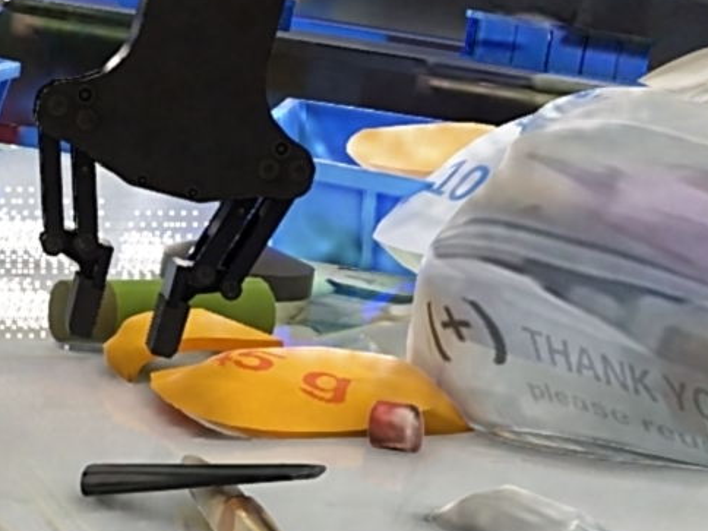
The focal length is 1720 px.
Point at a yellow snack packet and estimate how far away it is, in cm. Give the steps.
Pixel: (293, 385)
Edge pixels: (191, 365), (462, 432)
Apparent span = √((462 - 191)² + (432 - 365)²) = 279 px
Actual span ≈ 12.1 cm
Depth = focal length · actual span / apparent span = 1720 · 12.1 / 279 = 74.6 cm
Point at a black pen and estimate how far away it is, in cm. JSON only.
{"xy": [151, 481], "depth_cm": 56.2}
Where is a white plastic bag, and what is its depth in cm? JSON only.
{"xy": [544, 328], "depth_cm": 73.4}
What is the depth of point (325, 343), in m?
0.878
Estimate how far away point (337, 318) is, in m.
0.948
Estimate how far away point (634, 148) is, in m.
0.840
